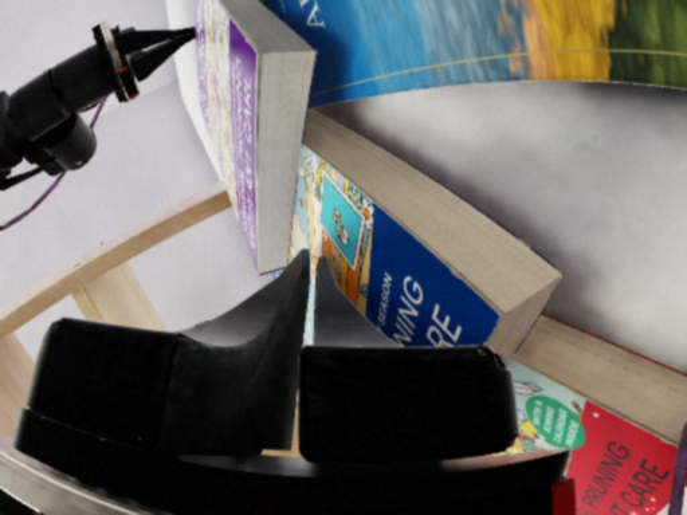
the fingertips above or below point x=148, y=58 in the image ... below
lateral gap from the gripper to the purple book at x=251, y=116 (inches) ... 0.8 left
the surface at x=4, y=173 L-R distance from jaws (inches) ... 12.3 left
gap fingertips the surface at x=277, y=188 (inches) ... 1.2
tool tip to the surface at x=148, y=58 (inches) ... 9.7
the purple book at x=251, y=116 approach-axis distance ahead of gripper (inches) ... 1.0
